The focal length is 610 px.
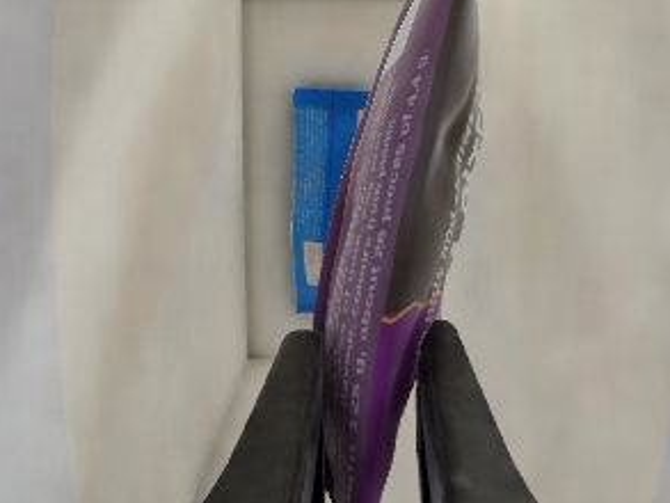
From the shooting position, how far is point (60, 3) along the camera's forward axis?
11.8 cm

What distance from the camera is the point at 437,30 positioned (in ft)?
0.284

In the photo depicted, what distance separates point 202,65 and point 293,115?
0.106 metres

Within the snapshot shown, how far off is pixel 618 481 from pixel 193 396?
17.2 cm

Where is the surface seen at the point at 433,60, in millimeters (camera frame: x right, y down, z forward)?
(15, -29, 86)

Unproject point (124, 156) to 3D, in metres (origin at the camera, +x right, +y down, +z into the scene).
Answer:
(-0.057, -0.027, 0.167)

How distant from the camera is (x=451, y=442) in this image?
76mm

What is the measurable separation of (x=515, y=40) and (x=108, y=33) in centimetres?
14.4

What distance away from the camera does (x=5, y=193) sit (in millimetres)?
106

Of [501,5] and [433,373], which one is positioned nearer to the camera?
[433,373]

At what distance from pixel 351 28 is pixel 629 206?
0.698 ft

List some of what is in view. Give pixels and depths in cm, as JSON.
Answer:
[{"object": "purple snack pack", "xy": [401, 293], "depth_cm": 8.4}]

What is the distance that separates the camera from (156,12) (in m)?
0.176

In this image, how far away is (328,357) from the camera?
0.097 m

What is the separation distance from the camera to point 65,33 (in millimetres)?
123

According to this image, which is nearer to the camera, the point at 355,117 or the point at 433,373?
the point at 433,373

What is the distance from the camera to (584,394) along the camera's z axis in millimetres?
176
